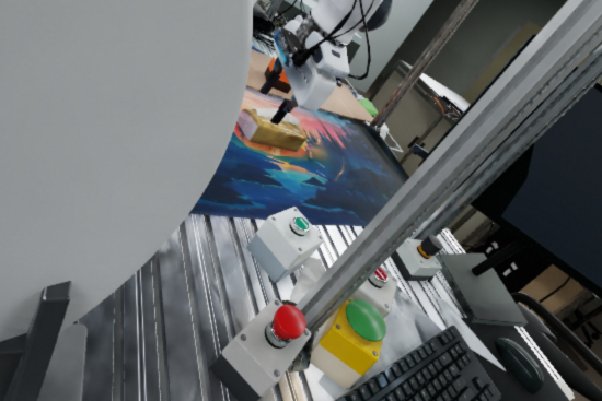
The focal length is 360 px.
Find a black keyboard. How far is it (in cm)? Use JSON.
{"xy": [446, 378], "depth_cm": 53.9}
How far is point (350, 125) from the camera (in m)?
1.26
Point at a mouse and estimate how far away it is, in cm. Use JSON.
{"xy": [519, 355], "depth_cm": 69.5}
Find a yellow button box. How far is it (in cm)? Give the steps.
Pixel: (351, 334)
Opposite edges: (324, 372), (377, 310)
Span in the image = sqrt((377 - 324)^2 + (372 - 310)^2) = 82 px
Actual span ≈ 10.1 cm
Distance from the camera = focal length * actual span / span in the image = 360 * 10.1 / 82 = 44.3 cm
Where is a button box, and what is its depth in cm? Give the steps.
Pixel: (277, 333)
Opposite edges: (226, 388), (302, 313)
Span in the image = sqrt((302 - 226)^2 + (388 - 313)^2) = 107 px
Actual span ≈ 10.9 cm
Distance from the camera = focal length * actual span / span in the image = 360 * 10.9 / 107 = 36.7 cm
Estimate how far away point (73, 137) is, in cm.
16.7
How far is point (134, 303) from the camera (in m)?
0.39
